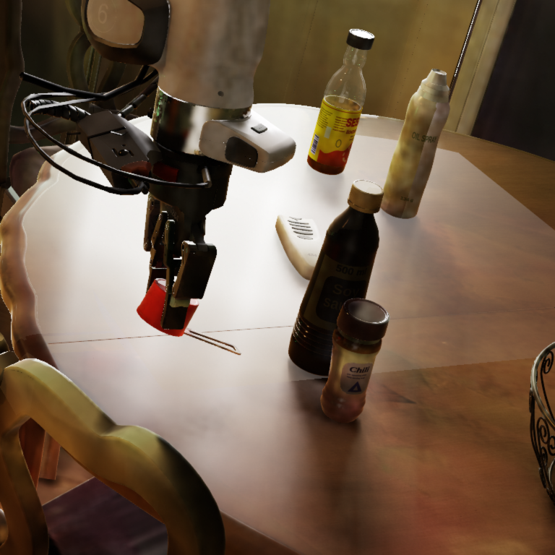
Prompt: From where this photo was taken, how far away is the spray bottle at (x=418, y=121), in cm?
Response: approximately 171 centimeters

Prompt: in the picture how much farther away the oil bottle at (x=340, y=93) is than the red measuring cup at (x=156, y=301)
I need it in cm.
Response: approximately 54 centimeters

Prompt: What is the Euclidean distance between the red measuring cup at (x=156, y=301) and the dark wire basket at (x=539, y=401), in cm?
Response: approximately 37 centimeters

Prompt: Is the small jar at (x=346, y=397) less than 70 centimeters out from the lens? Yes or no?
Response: no

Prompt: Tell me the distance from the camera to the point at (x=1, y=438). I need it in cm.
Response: approximately 103 centimeters

